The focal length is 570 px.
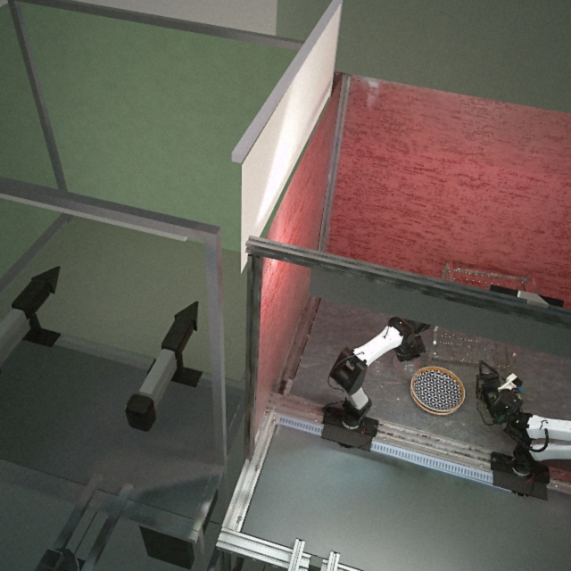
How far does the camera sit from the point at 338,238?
2.524m

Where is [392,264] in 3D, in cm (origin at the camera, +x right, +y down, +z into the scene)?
(47.9, -9.4, 254.0)

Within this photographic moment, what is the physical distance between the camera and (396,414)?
83.48 inches

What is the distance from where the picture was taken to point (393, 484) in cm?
192.0

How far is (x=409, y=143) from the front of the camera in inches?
83.16

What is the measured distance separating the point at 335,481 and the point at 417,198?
1.128 m

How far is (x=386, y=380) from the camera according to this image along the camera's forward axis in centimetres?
222.9

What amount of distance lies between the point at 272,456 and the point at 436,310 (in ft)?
3.148

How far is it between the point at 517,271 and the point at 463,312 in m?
1.269

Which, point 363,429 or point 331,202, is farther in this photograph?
point 331,202

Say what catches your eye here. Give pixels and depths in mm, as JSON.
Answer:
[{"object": "patterned plate", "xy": [426, 390], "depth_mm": 2186}, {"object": "silver dish rack", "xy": [524, 283], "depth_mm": 2184}]

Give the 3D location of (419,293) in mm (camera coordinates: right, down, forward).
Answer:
(293, 17, 1234)

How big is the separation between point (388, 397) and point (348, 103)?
1.116 metres

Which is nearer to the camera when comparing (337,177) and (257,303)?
(257,303)

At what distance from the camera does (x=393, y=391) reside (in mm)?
2195

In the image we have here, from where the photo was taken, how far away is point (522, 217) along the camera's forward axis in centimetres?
219.1

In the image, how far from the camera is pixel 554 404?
7.207ft
